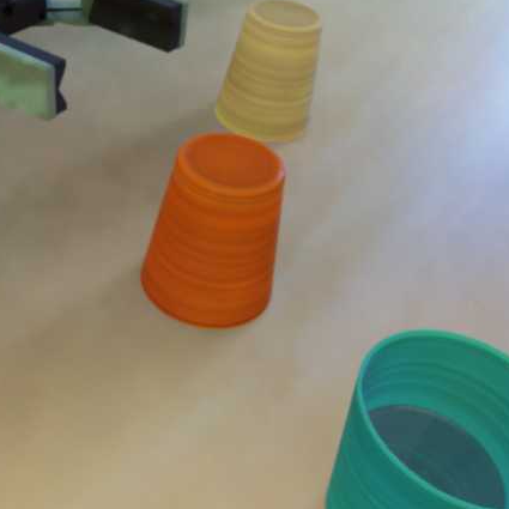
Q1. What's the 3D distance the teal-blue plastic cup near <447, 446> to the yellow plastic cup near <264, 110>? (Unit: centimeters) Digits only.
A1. 29.8

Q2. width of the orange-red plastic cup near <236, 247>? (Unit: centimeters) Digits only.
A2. 6.4

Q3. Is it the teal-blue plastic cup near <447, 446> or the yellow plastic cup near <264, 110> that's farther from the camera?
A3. yellow plastic cup

